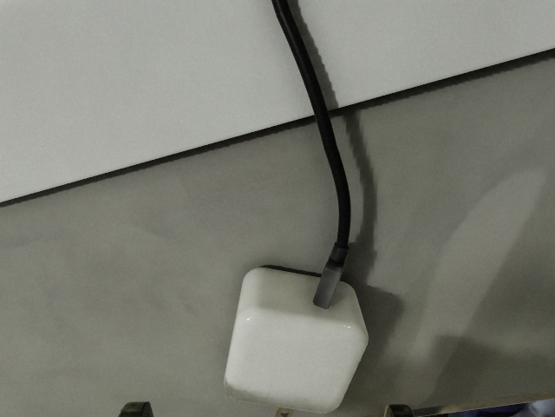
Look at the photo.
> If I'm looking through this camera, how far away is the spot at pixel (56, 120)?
roughly 0.098 meters
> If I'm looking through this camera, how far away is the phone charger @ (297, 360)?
roughly 0.110 meters
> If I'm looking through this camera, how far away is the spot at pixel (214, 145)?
roughly 0.108 meters
